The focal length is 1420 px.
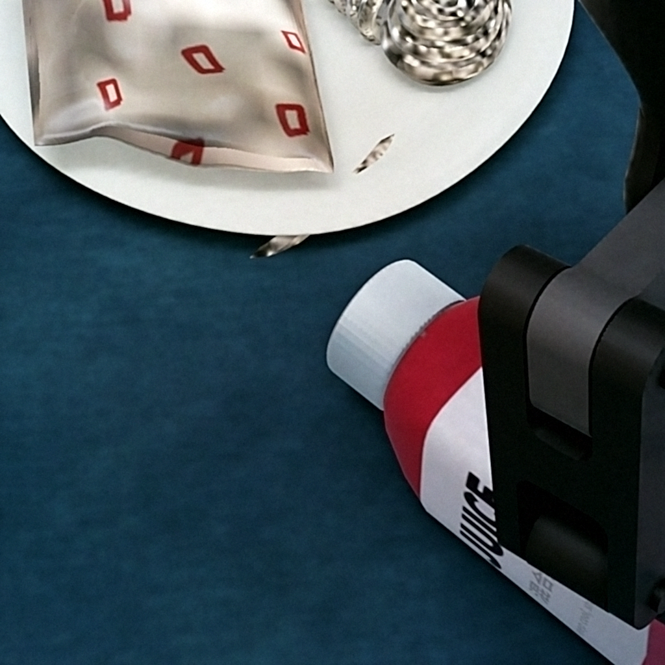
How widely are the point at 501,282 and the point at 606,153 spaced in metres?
0.311

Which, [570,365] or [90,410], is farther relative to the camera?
[90,410]

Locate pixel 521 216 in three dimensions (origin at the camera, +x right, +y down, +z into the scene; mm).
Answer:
(61, -37, 460)

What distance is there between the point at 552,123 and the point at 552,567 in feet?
0.973

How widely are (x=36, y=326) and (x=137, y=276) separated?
0.115 feet

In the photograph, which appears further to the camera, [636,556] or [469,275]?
[469,275]

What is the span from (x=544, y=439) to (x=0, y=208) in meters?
0.318

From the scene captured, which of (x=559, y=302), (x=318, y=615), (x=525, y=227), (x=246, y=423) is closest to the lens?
(x=559, y=302)

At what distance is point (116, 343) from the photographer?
17.26 inches

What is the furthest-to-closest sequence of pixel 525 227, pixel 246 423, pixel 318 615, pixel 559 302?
pixel 525 227 → pixel 246 423 → pixel 318 615 → pixel 559 302

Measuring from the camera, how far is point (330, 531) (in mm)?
404

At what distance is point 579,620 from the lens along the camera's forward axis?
0.368 metres

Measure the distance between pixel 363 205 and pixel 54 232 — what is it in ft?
0.332

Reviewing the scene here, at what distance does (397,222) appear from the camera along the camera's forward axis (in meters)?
0.460

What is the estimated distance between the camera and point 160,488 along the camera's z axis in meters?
0.412

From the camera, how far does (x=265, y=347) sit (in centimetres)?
43.6

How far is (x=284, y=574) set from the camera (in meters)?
0.397

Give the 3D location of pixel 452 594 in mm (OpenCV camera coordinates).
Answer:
(33, 72, 393)

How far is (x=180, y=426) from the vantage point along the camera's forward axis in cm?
42.3

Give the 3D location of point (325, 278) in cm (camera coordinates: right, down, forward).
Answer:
(-0.2, -1.7, 44.9)

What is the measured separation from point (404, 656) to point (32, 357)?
147 mm

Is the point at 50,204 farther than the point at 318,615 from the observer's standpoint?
Yes

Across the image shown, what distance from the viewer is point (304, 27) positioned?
47.9cm
